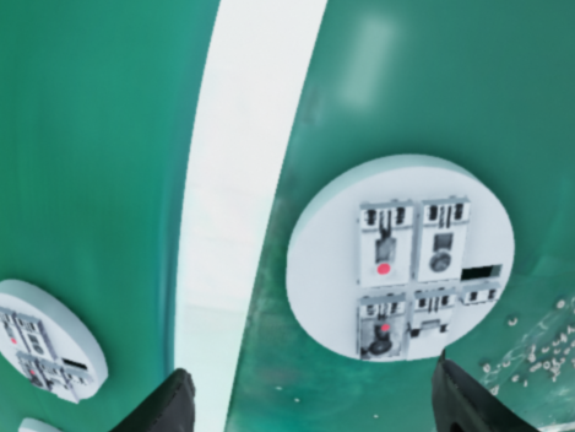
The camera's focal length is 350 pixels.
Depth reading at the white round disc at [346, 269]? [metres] roughly 0.141 m
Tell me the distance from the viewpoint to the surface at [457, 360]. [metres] roughly 0.188 m
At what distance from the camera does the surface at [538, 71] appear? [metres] roughly 0.113 m
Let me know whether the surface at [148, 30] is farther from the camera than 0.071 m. yes
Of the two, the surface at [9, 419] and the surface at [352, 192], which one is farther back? the surface at [9, 419]
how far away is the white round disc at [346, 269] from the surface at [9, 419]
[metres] roughly 0.481 m
